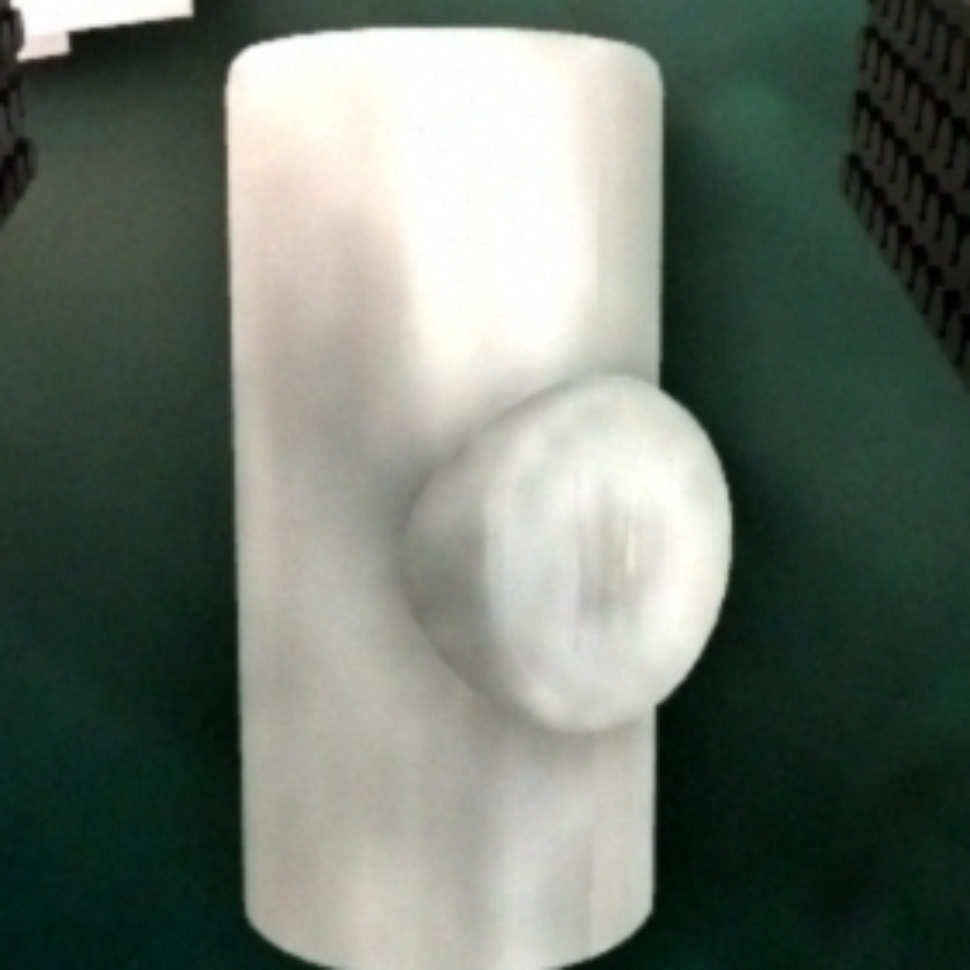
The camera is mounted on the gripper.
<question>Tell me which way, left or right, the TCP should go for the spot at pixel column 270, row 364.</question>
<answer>left</answer>
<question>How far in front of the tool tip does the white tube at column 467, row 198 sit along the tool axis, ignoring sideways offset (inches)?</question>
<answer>0.7 inches</answer>
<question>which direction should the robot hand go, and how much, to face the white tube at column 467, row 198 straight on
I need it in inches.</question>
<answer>right by 0.1 inches and down by 0.7 inches</answer>
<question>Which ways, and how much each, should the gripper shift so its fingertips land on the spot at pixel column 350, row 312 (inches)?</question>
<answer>left by 0.4 inches, down by 1.1 inches and forward by 0.7 inches</answer>
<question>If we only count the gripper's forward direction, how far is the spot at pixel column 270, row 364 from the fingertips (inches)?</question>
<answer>0.8 inches</answer>
